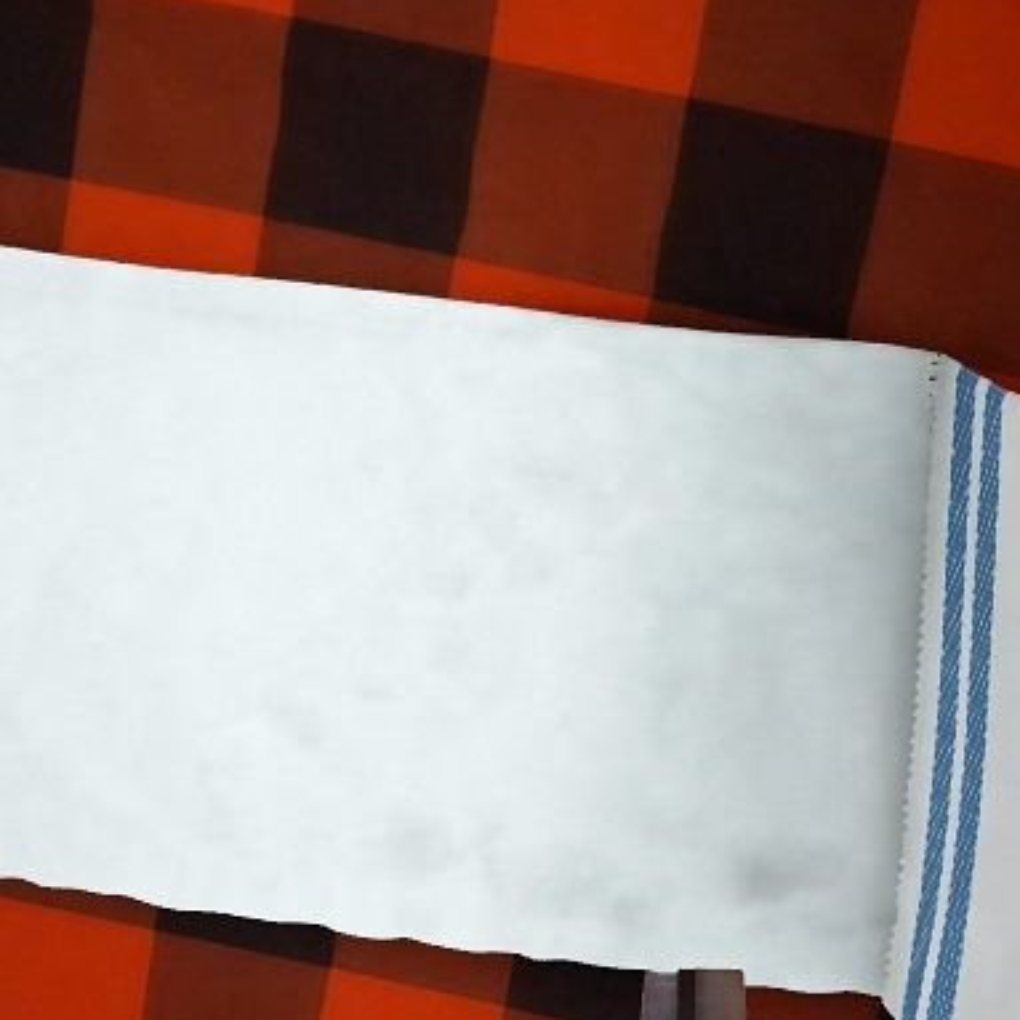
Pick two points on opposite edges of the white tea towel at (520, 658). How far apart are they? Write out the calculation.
Actual span ≈ 13.8 cm
Opposite edges: (488, 950), (558, 314)
Apparent span = sqrt((558 - 488)^2 + (950 - 314)^2) = 640 px
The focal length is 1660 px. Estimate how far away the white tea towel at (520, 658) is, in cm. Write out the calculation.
Depth = focal length * actual span / apparent span = 1660 * 13.8 / 640 = 35.8 cm
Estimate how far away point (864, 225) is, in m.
0.330
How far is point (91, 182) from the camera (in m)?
0.339
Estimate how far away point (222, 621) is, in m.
0.352
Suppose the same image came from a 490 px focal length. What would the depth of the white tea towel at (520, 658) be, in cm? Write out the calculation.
Depth = focal length * actual span / apparent span = 490 * 13.8 / 640 = 10.6 cm
